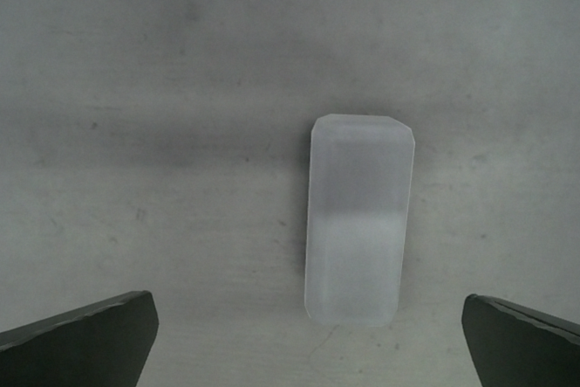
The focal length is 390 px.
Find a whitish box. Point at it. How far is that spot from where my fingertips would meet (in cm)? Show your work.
Where the fingertips would meet: pixel (309, 286), depth ≈ 9.9 cm
Whitish box: pixel (377, 205), depth ≈ 14.9 cm
Forward = object depth - fingertip depth = 14.9 - 9.9 = 5.0 cm
Right of the fingertips ≈ 2.6 cm
Down from the fingertips ≈ -1.5 cm
Distance = √(forward² + right² + down²) = √(5.0² + 2.6² + (-1.5)²) = 5.8 cm
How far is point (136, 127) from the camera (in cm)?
17.5
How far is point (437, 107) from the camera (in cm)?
17.3
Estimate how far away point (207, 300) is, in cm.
19.6
